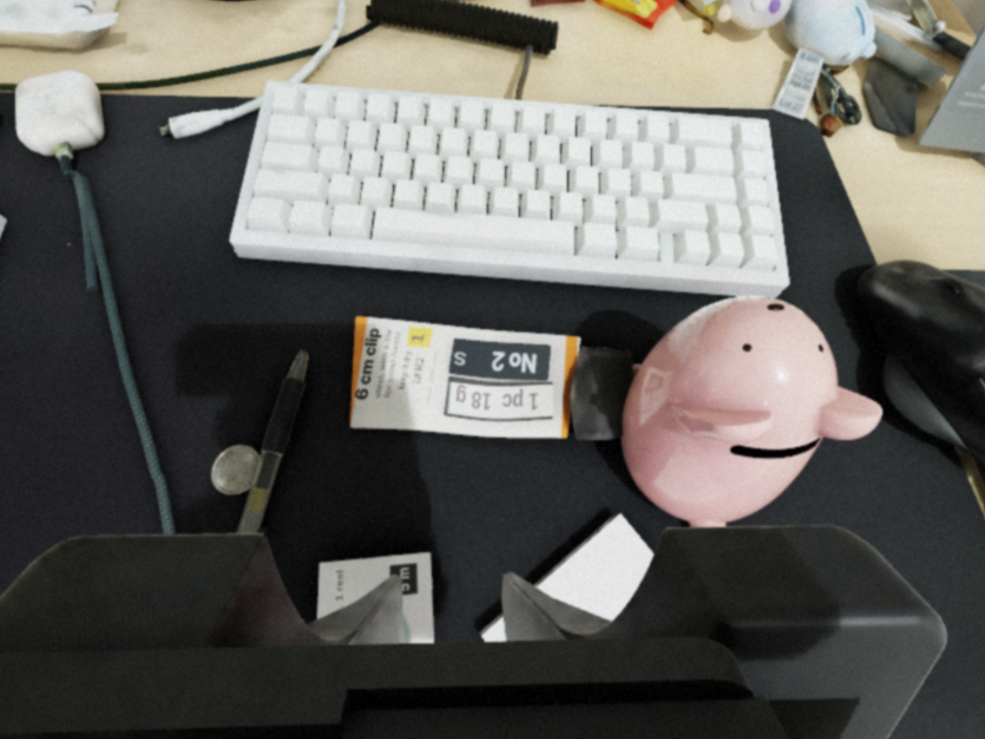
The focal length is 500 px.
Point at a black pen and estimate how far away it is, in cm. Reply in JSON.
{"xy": [288, 399], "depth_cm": 25.3}
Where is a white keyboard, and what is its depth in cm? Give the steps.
Pixel: (425, 180)
Edge pixels: (246, 168), (780, 209)
Span in pixels = √((780 − 246)² + (209 − 168)²) = 536 px
Actual span ≈ 31.4 cm
Distance = focal length × actual span ÷ span in pixels = 500 × 31.4 ÷ 536 = 29.3 cm
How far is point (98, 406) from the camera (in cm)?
25.9
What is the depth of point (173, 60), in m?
0.376
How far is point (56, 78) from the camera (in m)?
0.326
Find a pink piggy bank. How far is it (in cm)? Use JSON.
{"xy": [735, 420], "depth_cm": 17.1}
